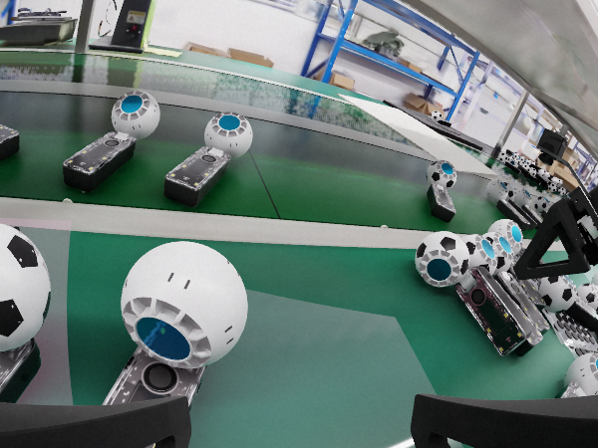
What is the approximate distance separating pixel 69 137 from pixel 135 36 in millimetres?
747

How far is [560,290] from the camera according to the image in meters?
0.356

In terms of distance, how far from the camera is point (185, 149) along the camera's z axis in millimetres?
440

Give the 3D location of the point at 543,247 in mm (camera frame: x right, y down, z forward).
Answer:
(268, 26, 288)

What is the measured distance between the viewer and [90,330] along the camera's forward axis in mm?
182

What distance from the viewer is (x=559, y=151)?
9.66 inches

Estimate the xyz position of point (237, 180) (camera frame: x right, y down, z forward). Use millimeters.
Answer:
(-79, -56, 416)

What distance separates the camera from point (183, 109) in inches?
22.70

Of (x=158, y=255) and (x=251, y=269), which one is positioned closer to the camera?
(x=158, y=255)

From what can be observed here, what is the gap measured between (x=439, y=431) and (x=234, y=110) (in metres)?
0.681

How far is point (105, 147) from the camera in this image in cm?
32.2

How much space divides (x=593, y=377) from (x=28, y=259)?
1.603 ft

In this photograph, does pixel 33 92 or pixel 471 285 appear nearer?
pixel 471 285

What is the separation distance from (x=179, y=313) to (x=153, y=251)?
3.6 cm

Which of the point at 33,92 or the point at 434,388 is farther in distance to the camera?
the point at 33,92

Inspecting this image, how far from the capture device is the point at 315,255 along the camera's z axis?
0.339m

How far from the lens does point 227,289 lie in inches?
5.62
